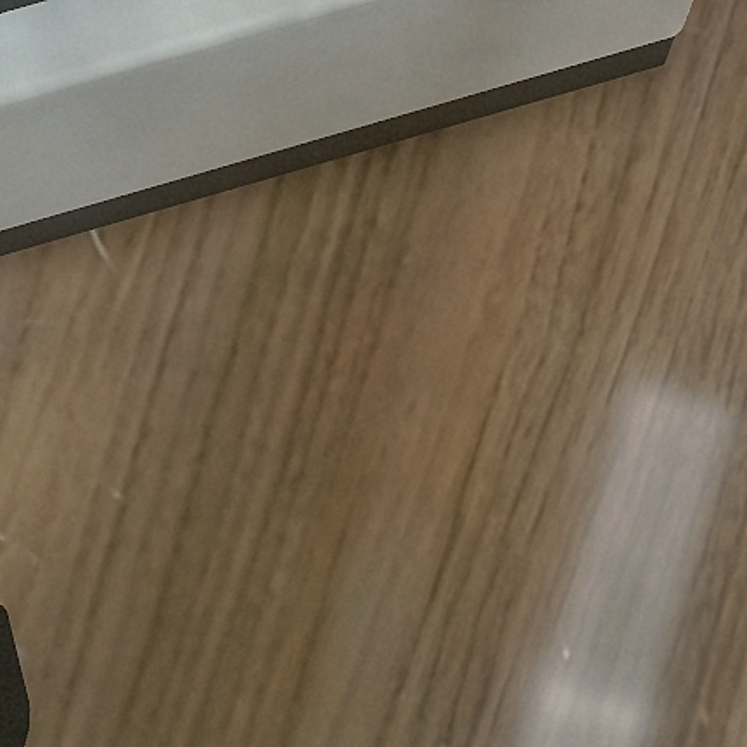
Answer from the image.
Question: Along the tool's pointing axis, how far past the tip is the spot at pixel 739,118?
(a) 19.5 cm (b) 52.9 cm (c) 87.1 cm (d) 32.1 cm
Answer: a

Question: Measure how far the spot at pixel 25,70 is from the gripper's fingertips.
(a) 22.4 cm (b) 14.1 cm (c) 5.6 cm (d) 8.9 cm
Answer: b

Question: Is the spot at pixel 739,118 positioned to the left or right of the gripper in this frame?
(a) right (b) left
Answer: a

